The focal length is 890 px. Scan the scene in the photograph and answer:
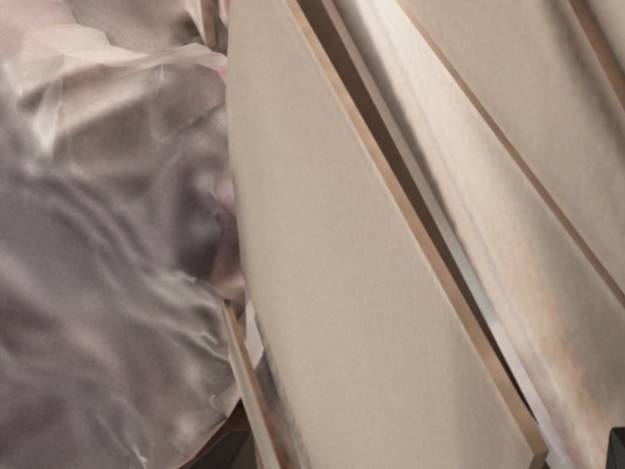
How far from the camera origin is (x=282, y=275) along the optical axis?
24.7cm

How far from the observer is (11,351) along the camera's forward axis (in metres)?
0.339

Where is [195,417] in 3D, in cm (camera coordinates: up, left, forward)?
(-7.5, 4.8, 36.6)

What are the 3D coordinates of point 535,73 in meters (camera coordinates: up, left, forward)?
(0.023, -0.032, 0.124)

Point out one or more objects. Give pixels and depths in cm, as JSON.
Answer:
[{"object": "beige panel", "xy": [372, 365], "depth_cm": 17.4}]

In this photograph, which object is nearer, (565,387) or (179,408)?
(565,387)

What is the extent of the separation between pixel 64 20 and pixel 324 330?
267 mm

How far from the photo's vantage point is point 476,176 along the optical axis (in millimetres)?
147

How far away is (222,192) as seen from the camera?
301mm

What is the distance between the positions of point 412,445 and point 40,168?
0.698 feet

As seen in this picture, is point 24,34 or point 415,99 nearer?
point 415,99

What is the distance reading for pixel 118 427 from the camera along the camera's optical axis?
37.2cm

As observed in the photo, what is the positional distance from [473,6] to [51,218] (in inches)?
9.14

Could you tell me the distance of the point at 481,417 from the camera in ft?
0.402

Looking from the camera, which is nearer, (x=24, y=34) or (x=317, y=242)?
(x=317, y=242)

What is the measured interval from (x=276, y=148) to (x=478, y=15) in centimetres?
9.4

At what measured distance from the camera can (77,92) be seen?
1.012ft

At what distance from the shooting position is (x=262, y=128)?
238 mm
